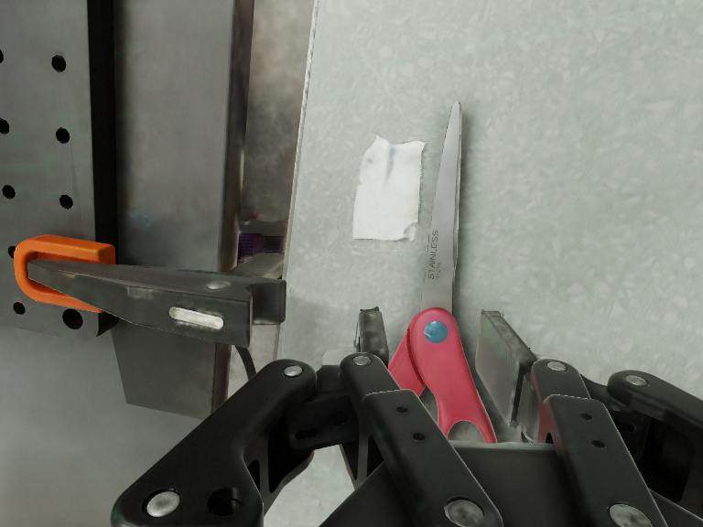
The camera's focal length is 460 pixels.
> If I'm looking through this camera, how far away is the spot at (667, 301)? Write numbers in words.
One hundred eighty millimetres
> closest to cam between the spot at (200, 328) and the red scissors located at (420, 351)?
The spot at (200, 328)
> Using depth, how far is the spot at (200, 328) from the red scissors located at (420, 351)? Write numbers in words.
Eighty-nine millimetres
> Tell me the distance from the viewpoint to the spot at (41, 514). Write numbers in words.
Two hundred fifty-five millimetres
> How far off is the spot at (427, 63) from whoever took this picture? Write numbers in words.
One hundred seventy-one millimetres
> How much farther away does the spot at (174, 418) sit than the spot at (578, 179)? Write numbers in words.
Forty-nine millimetres
